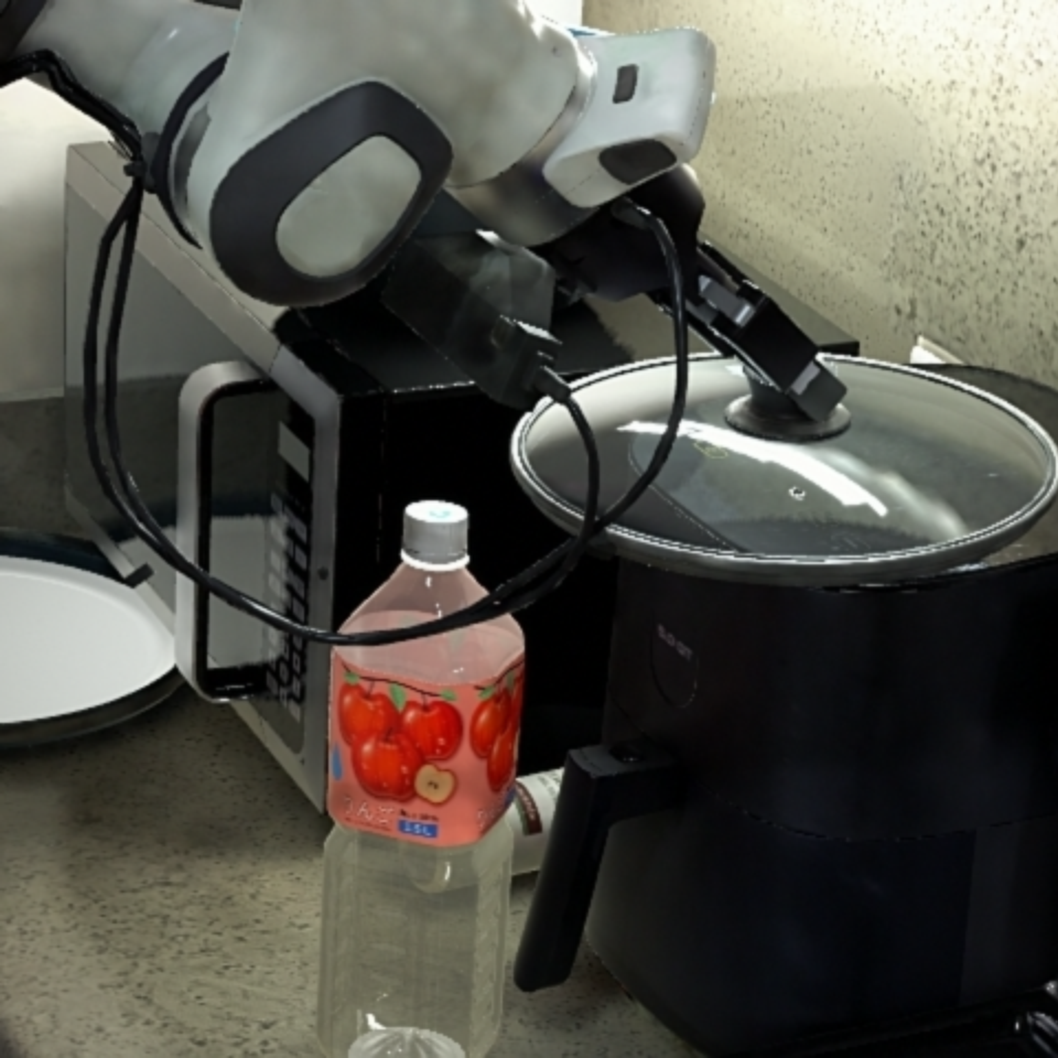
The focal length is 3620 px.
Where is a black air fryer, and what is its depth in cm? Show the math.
Location: (730, 887)
Endpoints: (548, 831), (960, 980)
Apparent size = sqrt((960 - 548)**2 + (980 - 831)**2) = 438 px
Real size ~ 22.2 cm
Depth = focal length * real size / apparent size = 3620 * 22.2 / 438 = 183.5 cm
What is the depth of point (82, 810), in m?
2.09
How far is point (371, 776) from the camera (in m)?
1.76
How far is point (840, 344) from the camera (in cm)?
208.5
